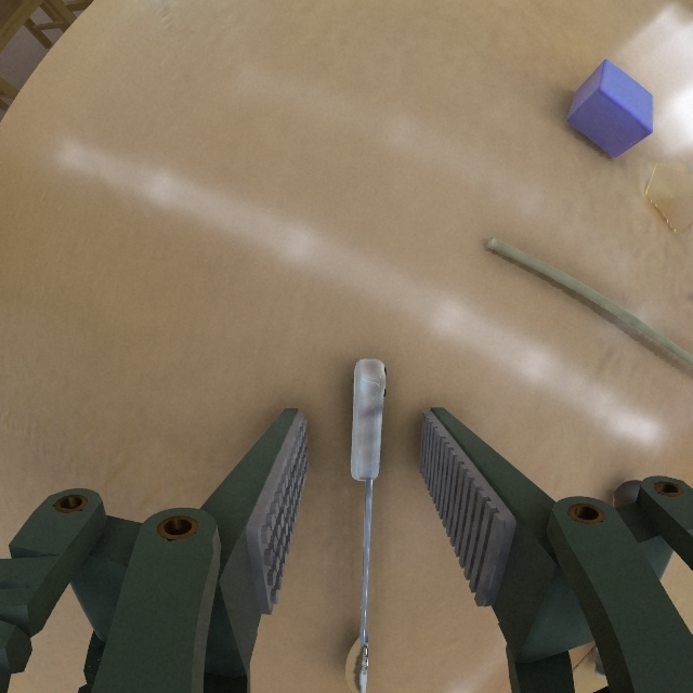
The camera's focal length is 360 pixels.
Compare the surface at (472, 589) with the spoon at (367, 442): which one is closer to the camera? The surface at (472, 589).
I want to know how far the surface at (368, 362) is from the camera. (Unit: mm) About 104 mm.
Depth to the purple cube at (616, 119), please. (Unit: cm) About 9.9 cm.
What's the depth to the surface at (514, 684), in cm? About 3.6 cm.
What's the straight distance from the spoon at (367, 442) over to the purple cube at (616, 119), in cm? About 16.3 cm.
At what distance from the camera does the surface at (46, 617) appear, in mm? About 21 mm.
